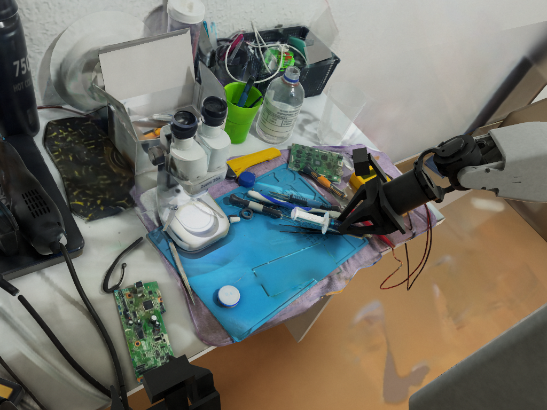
Estimate how far from the lens the purple cloth near column 333, row 285 is.
Answer:
Around 772 millimeters.
What's the depth of the syringe near column 333, row 225 in this frame?
Answer:
Around 772 millimeters.
Depth to the green circuit board near column 150, row 354, please.
Answer:
Around 628 millimeters.
Depth reading at the black heat gun near column 46, row 219?
Answer:
Around 628 millimeters.
Find the depth of the patterned pouch near column 88, row 180.
Answer:
Around 780 millimeters.
Kindly provide the distance between the syringe near column 333, row 225 and the white stereo microscope near column 190, row 155.
Answer:
Around 281 millimeters.
